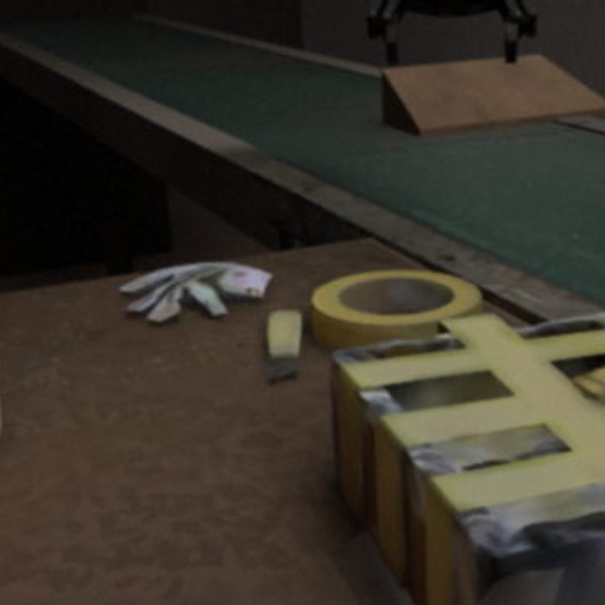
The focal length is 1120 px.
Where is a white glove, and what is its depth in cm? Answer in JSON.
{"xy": [208, 282], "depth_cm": 80.1}
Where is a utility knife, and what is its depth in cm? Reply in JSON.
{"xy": [285, 321], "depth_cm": 73.8}
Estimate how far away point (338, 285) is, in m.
0.759
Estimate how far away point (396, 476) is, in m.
0.440
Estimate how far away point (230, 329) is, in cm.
75.0
